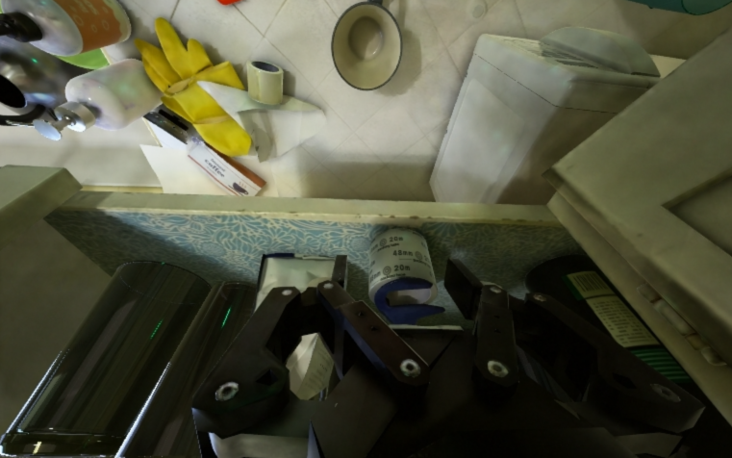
In the depth comparison of the paper towel @ (290, 121) and the dark blue holder @ (406, 292), the closer one is the dark blue holder.
Of the yellow rubber gloves @ (181, 67) and the point at (454, 349), the one in front from the camera's view is the point at (454, 349).
The depth of the point at (634, 155) is 154 millimeters.
From the lens, the gray mug @ (374, 39) is about 402 millimeters away.
From the lens, the white soap dispenser @ (99, 90) is about 342 millimeters away.
The distance from the camera to the point at (628, 55) is 250 millimeters.
